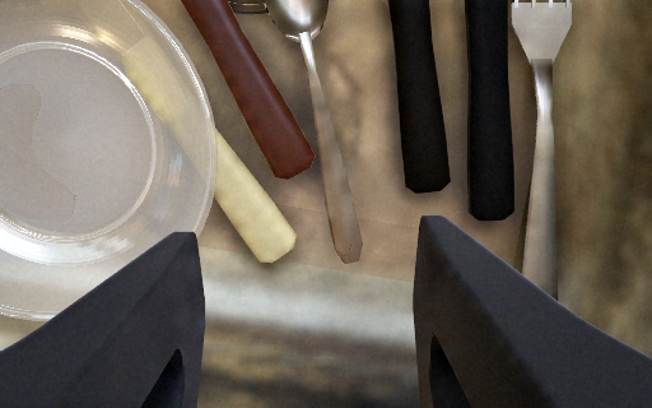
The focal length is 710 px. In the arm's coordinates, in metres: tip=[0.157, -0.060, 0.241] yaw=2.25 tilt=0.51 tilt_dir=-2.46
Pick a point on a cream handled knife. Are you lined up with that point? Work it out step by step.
Cream handled knife: pixel (237, 203)
Spot straight below the gripper: (319, 177)
Error right in the image ≈ -0.030 m
Error up in the image ≈ -0.009 m
Image right, in the arm's axes = (cos(yaw), sin(yaw)) = (cos(2.25), sin(2.25)) = (-0.628, 0.778)
Image up, in the arm's axes = (-sin(yaw), cos(yaw)) = (-0.778, -0.628)
Move = error right × image right + error up × image up = -0.030 × (-0.628, 0.778) + (-0.009) × (-0.778, -0.628) = (0.026, -0.018) m
New position = tip + move = (0.157, -0.060) + (0.026, -0.018) = (0.183, -0.078) m
Distance to move = √(0.026² + (-0.018)²) = 0.032 m
Lined up (within 0.02 m)? 0.032 ≥ 0.02, so no
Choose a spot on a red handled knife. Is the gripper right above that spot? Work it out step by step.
Red handled knife: pixel (275, 138)
Spot straight below the gripper: (319, 177)
Error right in the image ≈ -0.016 m
Error up in the image ≈ 0.015 m
Image right, in the arm's axes = (cos(yaw), sin(yaw)) = (cos(2.25), sin(2.25)) = (-0.628, 0.778)
Image up, in the arm's axes = (-sin(yaw), cos(yaw)) = (-0.778, -0.628)
Move = error right × image right + error up × image up = -0.016 × (-0.628, 0.778) + 0.015 × (-0.778, -0.628) = (-0.002, -0.022) m
New position = tip + move = (0.157, -0.060) + (-0.002, -0.022) = (0.155, -0.082) m
Distance to move = √((-0.002)² + (-0.022)²) = 0.022 m
Lined up (within 0.02 m)? 0.022 ≥ 0.02, so no
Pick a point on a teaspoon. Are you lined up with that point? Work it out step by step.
Teaspoon: pixel (331, 189)
Spot straight below the gripper: (319, 177)
Error right in the image ≈ 0.005 m
Error up in the image ≈ -0.004 m
Image right, in the arm's axes = (cos(yaw), sin(yaw)) = (cos(2.25), sin(2.25)) = (-0.628, 0.778)
Image up, in the arm's axes = (-sin(yaw), cos(yaw)) = (-0.778, -0.628)
Move = error right × image right + error up × image up = 0.005 × (-0.628, 0.778) + (-0.004) × (-0.778, -0.628) = (0.000, 0.006) m
New position = tip + move = (0.157, -0.060) + (0.000, 0.006) = (0.157, -0.054) m
Distance to move = √(0.000² + 0.006²) = 0.006 m
Lined up (within 0.02 m)? 0.006 < 0.02, so yes
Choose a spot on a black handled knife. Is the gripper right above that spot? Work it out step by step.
Black handled knife: pixel (419, 131)
Spot straight below the gripper: (319, 177)
Error right in the image ≈ 0.037 m
Error up in the image ≈ 0.017 m
Image right, in the arm's axes = (cos(yaw), sin(yaw)) = (cos(2.25), sin(2.25)) = (-0.628, 0.778)
Image up, in the arm's axes = (-sin(yaw), cos(yaw)) = (-0.778, -0.628)
Move = error right × image right + error up × image up = 0.037 × (-0.628, 0.778) + 0.017 × (-0.778, -0.628) = (-0.036, 0.018) m
New position = tip + move = (0.157, -0.060) + (-0.036, 0.018) = (0.121, -0.042) m
Distance to move = √((-0.036)² + 0.018²) = 0.040 m
Lined up (within 0.02 m)? 0.040 ≥ 0.02, so no
